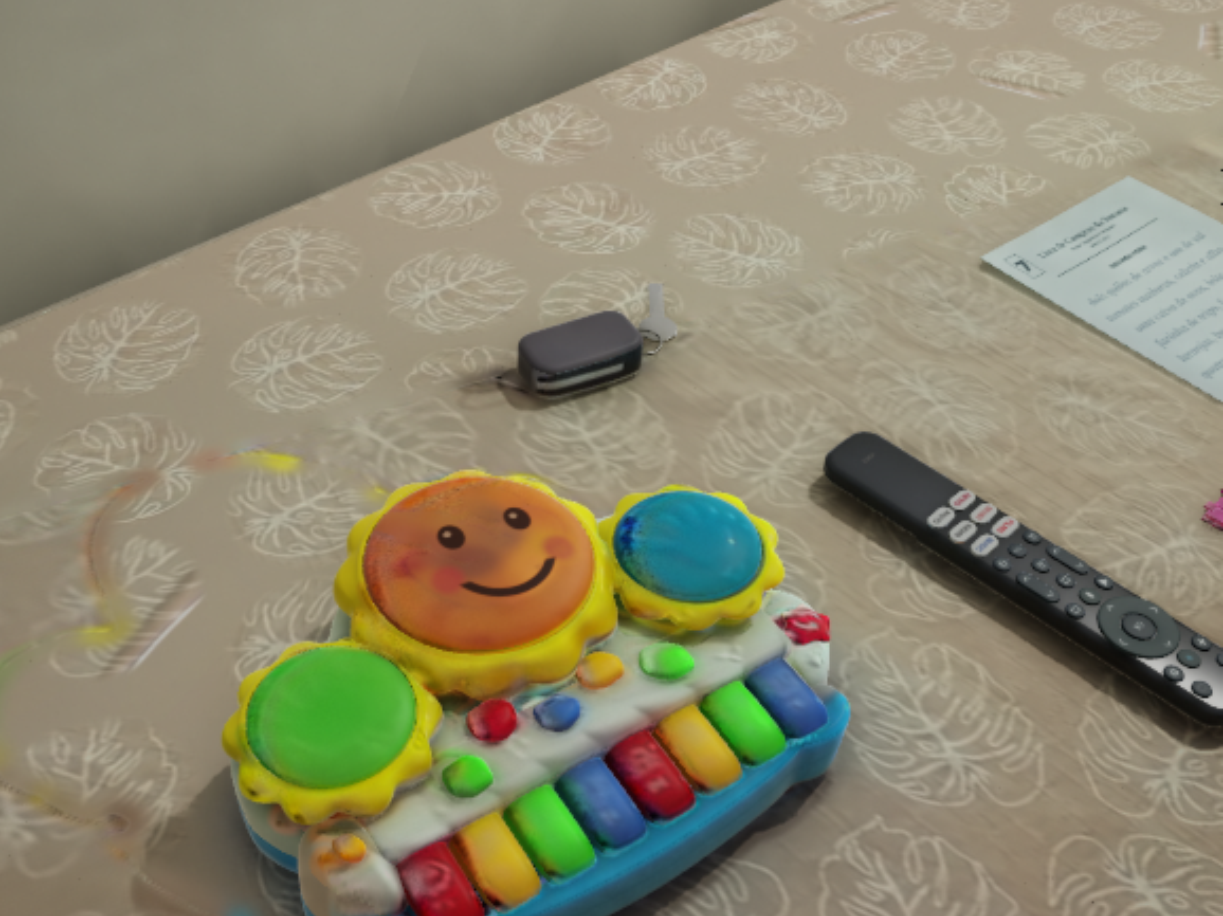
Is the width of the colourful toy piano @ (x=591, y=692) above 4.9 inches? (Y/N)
Y.

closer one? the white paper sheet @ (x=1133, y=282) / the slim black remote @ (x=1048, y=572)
The slim black remote.

